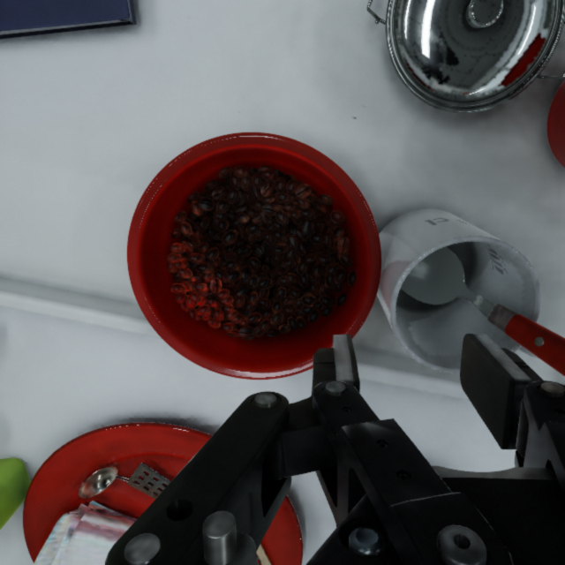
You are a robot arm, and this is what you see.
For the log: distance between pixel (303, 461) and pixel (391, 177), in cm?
25.0cm
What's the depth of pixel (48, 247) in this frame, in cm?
34.9cm
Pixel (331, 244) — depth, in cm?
30.2cm
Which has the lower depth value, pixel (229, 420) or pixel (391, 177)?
pixel (229, 420)
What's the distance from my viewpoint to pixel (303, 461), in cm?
11.4cm
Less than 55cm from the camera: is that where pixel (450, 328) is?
yes
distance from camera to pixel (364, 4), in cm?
28.9cm
